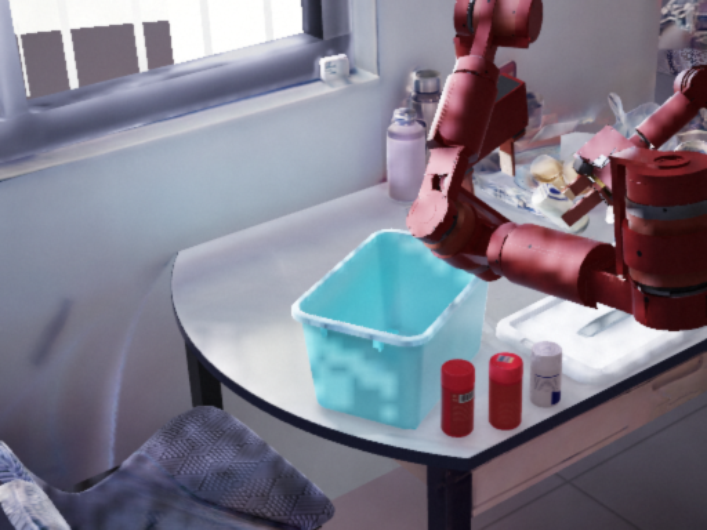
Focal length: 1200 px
**Report the depth value at the red bottle at (506, 417). Use m.**
1.7

**Report the depth value at the surface at (646, 82). Use m.**
2.9

**Report the depth value at the pink thermos bottle at (410, 155). Use m.**
2.4

**Report the depth value at the surface at (185, 199). Use m.**
2.2

**Report the depth value at the surface at (79, 141). Use m.**
2.2

**Report the depth value at the surface at (430, 516). Use m.**
1.8

**What's the distance to the surface at (381, 213) from the camera position, in m?**
2.4

**I'm trying to figure out if the surface at (477, 242) or the surface at (25, 198) is closer to the camera. Which?**
surface at (477, 242)

